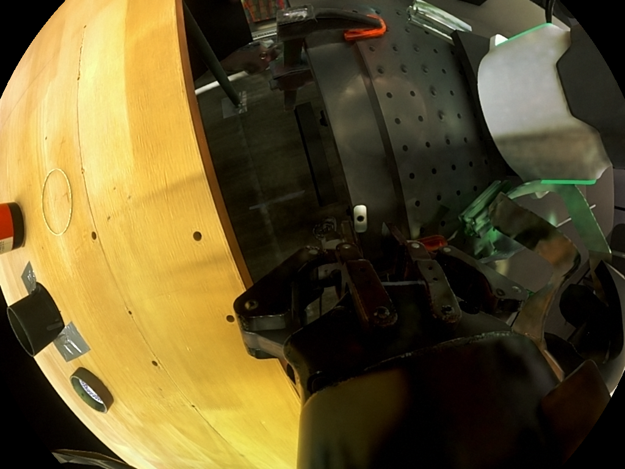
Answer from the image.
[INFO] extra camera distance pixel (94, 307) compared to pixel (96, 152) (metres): 0.03
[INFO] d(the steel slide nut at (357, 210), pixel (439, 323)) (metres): 0.14
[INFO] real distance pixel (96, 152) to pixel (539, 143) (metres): 0.41
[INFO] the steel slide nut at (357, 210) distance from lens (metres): 0.20
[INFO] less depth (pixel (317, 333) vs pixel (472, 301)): pixel (317, 333)
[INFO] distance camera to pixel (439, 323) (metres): 0.07
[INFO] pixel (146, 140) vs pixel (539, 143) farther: pixel (146, 140)
